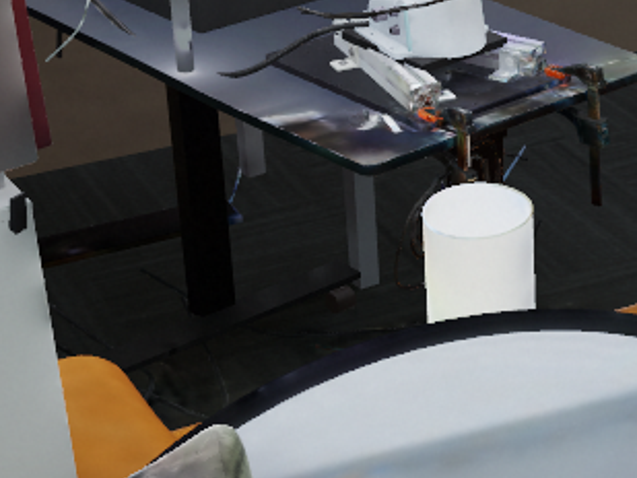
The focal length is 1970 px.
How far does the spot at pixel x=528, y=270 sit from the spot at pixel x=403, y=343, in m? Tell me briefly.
Best guess: 0.69 m.
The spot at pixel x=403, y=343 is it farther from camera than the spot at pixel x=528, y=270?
no
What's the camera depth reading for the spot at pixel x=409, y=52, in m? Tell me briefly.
Looks like 3.02 m.
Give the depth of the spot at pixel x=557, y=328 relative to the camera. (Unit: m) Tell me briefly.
About 1.91 m from the camera.
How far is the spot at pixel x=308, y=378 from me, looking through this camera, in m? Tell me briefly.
Close to 1.83 m.
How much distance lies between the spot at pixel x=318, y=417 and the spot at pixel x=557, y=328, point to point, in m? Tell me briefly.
Somewhere around 0.25 m.
